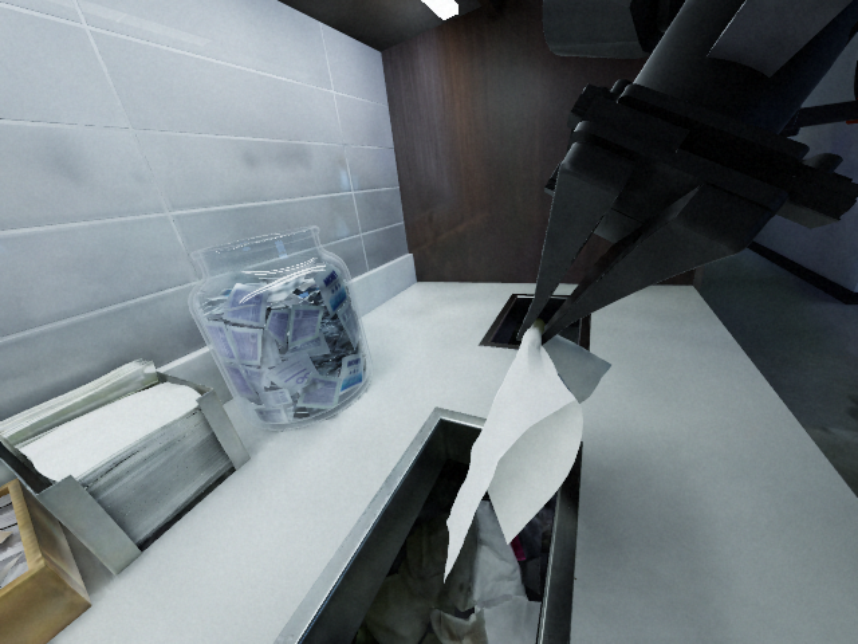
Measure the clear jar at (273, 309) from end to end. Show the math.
Physical span ≈ 25.6 cm
Opposite edges: (255, 236), (304, 426)
Apparent span = √((304 - 255)² + (426 - 236)²) = 196 px
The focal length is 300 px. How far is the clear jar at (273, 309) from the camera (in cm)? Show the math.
Depth = focal length · physical span / apparent span = 300 · 25.6 / 196 = 39.2 cm
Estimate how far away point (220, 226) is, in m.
0.490
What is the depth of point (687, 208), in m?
0.087
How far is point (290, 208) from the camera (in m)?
0.597
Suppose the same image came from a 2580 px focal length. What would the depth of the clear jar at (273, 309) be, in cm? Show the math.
Depth = focal length · physical span / apparent span = 2580 · 25.6 / 196 = 337.0 cm
